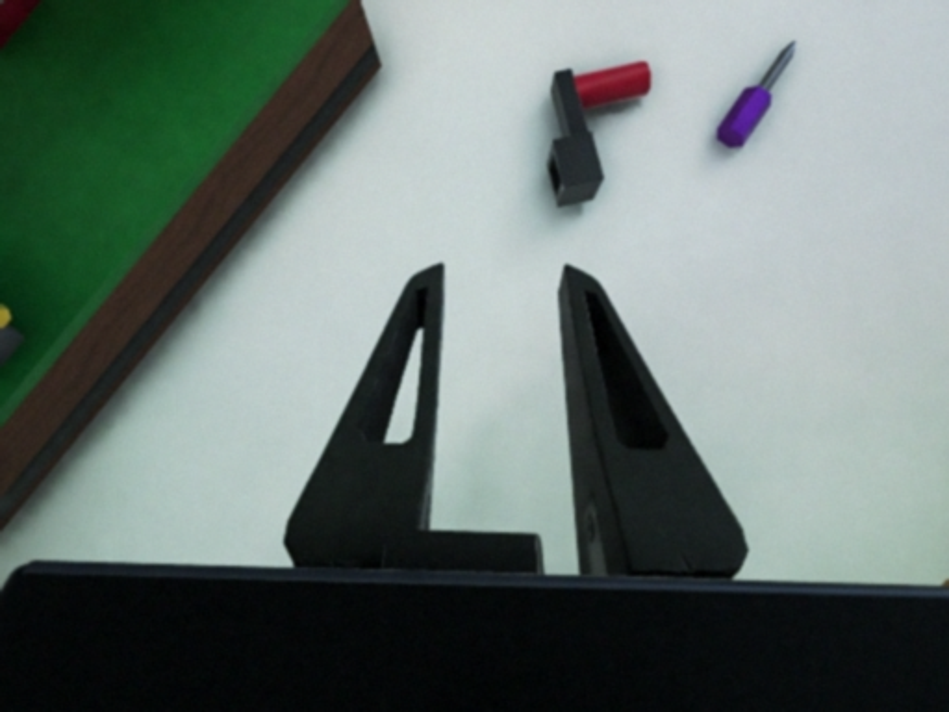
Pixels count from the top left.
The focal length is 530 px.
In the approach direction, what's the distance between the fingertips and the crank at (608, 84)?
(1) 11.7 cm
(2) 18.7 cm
1
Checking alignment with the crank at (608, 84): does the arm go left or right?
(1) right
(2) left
1
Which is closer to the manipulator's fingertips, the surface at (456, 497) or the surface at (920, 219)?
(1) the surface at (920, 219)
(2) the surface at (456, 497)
2
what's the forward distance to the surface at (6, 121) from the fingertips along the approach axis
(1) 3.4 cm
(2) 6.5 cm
2
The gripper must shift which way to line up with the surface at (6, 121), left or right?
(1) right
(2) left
2
